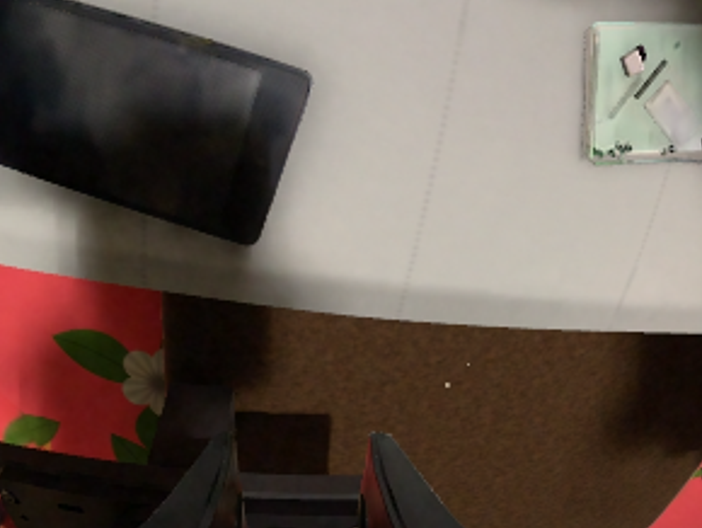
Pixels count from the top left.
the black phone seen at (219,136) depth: 15.3 cm
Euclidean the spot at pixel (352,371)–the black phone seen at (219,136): 22.2 cm
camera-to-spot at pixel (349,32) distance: 15.3 cm
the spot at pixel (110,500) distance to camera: 23.4 cm
